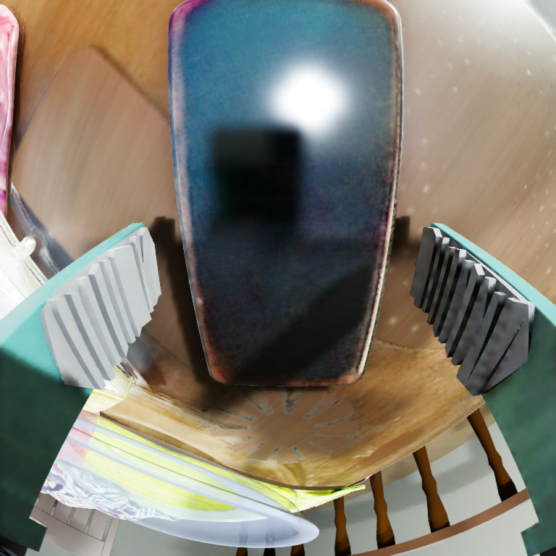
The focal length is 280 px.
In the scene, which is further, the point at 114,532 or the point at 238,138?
the point at 114,532

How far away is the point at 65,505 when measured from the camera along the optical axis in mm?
618

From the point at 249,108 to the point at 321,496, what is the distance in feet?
0.959

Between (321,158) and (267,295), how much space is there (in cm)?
5.1

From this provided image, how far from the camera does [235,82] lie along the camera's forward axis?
0.067 m

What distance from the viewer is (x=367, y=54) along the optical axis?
61 mm

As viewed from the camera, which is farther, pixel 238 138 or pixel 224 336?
pixel 224 336

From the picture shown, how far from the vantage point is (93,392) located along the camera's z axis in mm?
126

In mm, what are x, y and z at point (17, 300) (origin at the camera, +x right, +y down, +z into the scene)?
(-118, 10, 87)

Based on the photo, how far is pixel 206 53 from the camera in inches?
2.43

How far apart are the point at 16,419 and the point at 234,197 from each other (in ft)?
0.263

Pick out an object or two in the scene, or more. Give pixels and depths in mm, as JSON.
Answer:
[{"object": "black phone", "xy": [302, 113], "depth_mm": 71}, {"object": "translucent round lid", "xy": [246, 523], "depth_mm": 203}]

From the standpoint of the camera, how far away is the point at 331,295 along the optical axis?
9.9 cm

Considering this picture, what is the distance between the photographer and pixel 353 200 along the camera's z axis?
83 millimetres

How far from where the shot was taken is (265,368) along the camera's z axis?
0.388 ft

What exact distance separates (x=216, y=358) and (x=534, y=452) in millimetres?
115

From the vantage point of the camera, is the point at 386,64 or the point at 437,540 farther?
the point at 437,540

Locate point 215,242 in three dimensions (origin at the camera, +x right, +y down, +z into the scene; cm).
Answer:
(-2.1, -1.2, 9.1)
